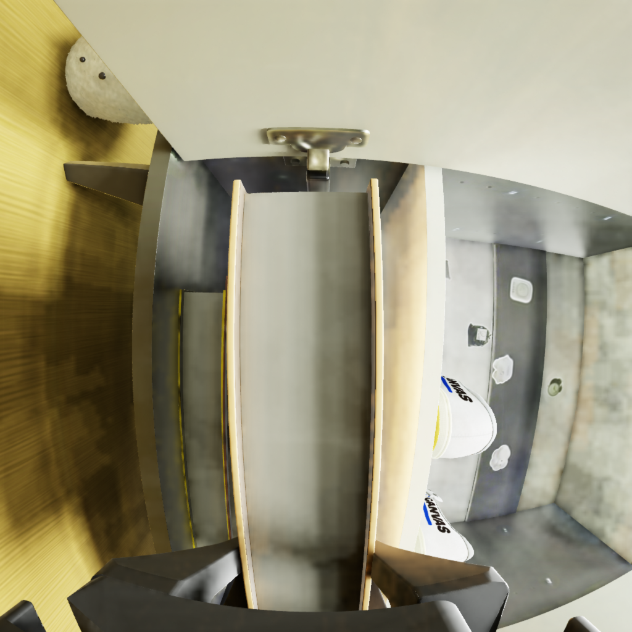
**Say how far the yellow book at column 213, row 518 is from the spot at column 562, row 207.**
488 millimetres

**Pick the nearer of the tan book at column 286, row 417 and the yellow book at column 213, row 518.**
the tan book

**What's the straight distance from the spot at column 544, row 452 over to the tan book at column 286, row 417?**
649 millimetres

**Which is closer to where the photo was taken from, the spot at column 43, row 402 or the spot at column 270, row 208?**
the spot at column 270, row 208

